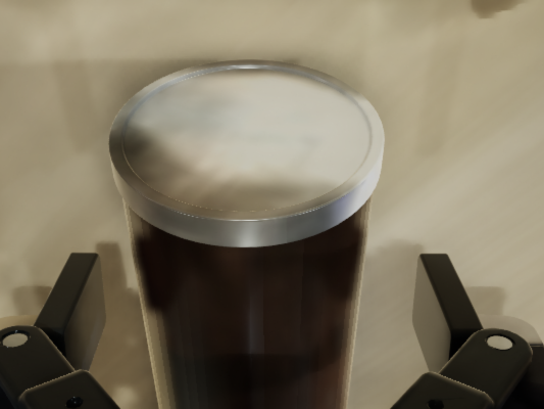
Distance of point (40, 323) from the lens? Report lengths in millimeters.

150mm

Figure out whether point (149, 193) or point (138, 321) is nearer the camera.

point (149, 193)

Is point (406, 182) nearer to the point the photo was taken from than point (56, 345)?

no

What's the camera's distance to point (237, 171)? Report lengths in millimeters.

141mm

need distance point (406, 182) to point (138, 321)
Report lengths in millimeters.

98mm

Less than 300mm between the lens and point (253, 100)?

yes

